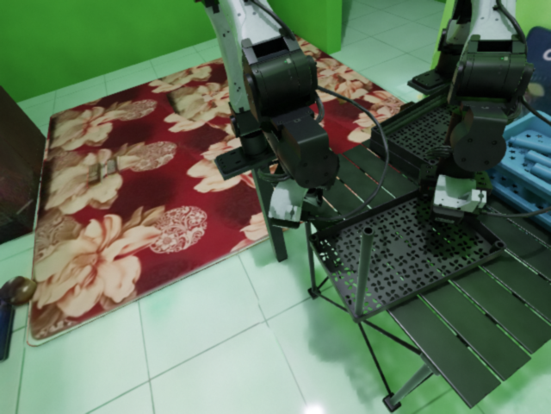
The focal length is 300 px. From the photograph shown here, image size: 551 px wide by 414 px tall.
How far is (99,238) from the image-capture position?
132.3 centimetres

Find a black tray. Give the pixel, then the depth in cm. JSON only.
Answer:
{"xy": [493, 251], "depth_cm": 49.1}

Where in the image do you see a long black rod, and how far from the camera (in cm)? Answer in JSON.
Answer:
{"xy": [363, 276], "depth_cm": 35.0}

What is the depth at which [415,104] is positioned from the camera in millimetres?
721

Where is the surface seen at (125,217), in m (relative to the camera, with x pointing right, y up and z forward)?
(-0.703, -0.050, 1.384)

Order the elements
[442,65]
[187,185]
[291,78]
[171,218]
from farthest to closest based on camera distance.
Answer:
[187,185]
[171,218]
[442,65]
[291,78]

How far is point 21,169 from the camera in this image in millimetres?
1556

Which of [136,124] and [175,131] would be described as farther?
[136,124]

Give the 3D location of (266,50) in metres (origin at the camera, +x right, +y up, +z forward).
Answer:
(-0.011, 0.190, 0.359)

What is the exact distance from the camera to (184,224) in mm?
1304

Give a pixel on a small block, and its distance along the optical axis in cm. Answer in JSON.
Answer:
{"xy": [94, 178], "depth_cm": 158.1}

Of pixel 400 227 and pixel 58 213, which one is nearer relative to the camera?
pixel 400 227

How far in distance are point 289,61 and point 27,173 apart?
1.844 meters

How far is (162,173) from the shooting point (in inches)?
61.30

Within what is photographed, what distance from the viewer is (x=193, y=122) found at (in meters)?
1.839

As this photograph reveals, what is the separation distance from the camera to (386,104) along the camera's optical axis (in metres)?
1.673

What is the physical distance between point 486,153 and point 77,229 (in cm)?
156.4

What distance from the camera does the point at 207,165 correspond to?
1.550 metres

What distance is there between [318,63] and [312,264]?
5.718ft

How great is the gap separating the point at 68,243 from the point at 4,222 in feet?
1.050
